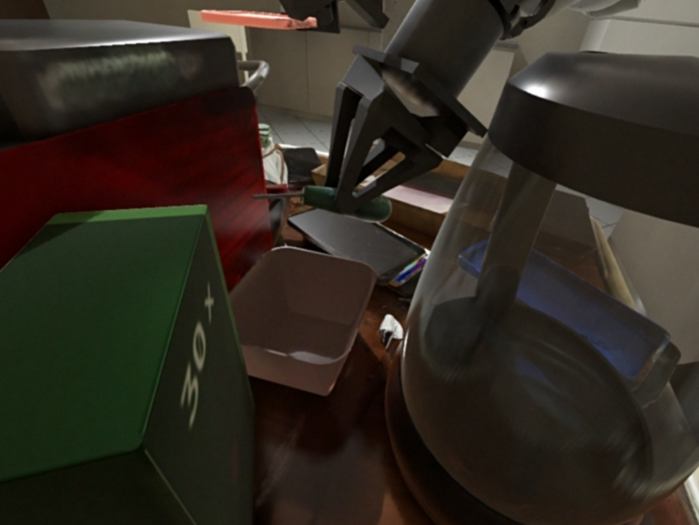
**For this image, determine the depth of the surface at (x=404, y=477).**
Roughly 209 millimetres from the viewpoint.

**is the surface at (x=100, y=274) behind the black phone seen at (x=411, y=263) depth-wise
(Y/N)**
N

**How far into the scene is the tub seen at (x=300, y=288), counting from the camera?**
The depth is 304 millimetres.

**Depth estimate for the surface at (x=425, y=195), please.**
Around 492 millimetres.

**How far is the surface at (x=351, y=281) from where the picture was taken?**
About 286 millimetres from the camera.

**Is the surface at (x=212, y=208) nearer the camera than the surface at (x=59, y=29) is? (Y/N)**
N

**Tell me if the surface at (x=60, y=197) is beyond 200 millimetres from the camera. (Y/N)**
N

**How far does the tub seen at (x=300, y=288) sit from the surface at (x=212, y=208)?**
Roughly 103 millimetres.

